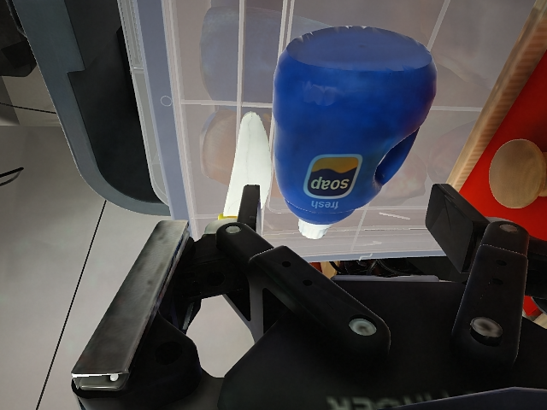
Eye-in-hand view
fingertip-to-spot at pixel (73, 4) distance: 203 mm
the spot at pixel (318, 218) approach depth from the gripper tips: 18 mm
end effector approach distance the spot at pixel (39, 40): 91 mm
gripper centering move for the spot at pixel (39, 40): left by 180 mm, then up by 65 mm
horizontal and vertical fingertip correction for the spot at pixel (318, 218): left by 8 mm, then down by 21 mm
